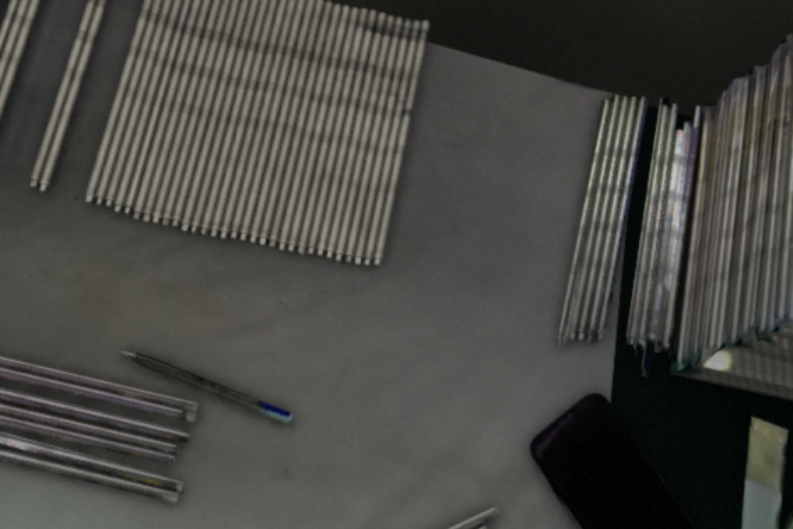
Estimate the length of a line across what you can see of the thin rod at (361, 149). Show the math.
Real span ≈ 22.7 cm
Opposite edges: (337, 261), (391, 15)
Span in pixels = √((391 − 337)² + (261 − 15)²) = 252 px
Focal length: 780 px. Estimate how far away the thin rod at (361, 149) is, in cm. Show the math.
Distance from the camera = focal length × real span ÷ span in pixels = 780 × 22.7 ÷ 252 = 70.3 cm
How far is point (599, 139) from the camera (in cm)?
68.9
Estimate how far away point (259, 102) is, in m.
0.658
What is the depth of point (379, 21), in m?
0.690
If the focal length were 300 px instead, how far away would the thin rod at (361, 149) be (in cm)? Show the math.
Distance from the camera = focal length × real span ÷ span in pixels = 300 × 22.7 ÷ 252 = 27.0 cm
